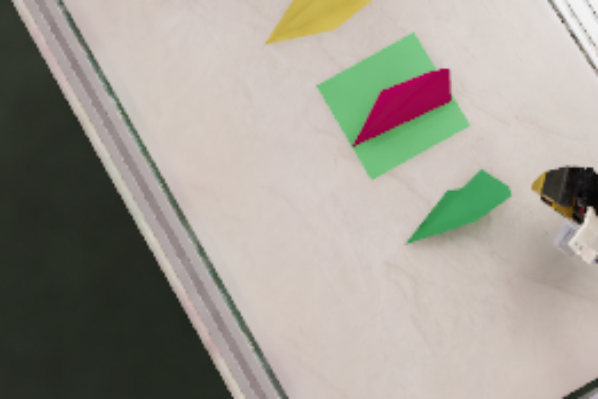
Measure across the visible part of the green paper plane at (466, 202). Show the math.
Real size ≈ 18.0 cm
Edge pixels: (407, 240), (500, 181)
Size in pixels = sqrt((500 - 407)^2 + (240 - 181)^2) = 110 px
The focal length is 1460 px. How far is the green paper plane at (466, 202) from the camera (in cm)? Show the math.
Depth = focal length * real size / size in pixels = 1460 * 18.0 / 110 = 238.9 cm
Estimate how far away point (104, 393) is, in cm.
318.3
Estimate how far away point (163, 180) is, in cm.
253.6
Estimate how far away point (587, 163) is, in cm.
240.6
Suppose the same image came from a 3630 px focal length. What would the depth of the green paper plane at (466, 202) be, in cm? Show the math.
Depth = focal length * real size / size in pixels = 3630 * 18.0 / 110 = 594.0 cm
